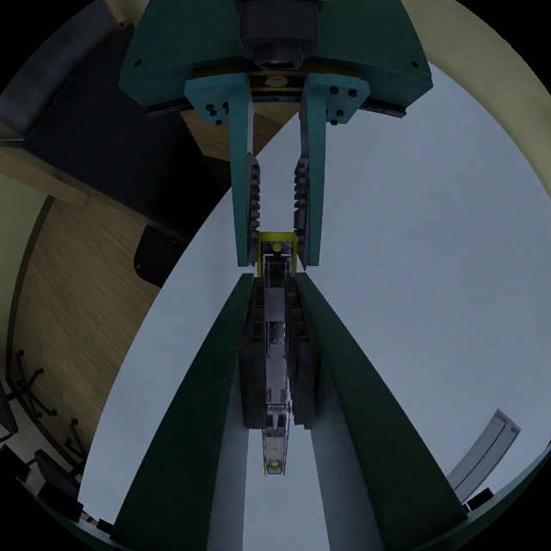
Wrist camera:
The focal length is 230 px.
the spot at pixel 402,153 distance from lens: 30.2 cm
the spot at pixel 137,191 distance from lens: 21.1 cm
the spot at pixel 115,411 distance from lens: 27.8 cm
the spot at pixel 269,487 distance from lens: 27.6 cm
the spot at pixel 442,207 distance from lens: 29.9 cm
the spot at pixel 108,303 distance from lens: 101.6 cm
the spot at pixel 108,257 z distance from camera: 102.7 cm
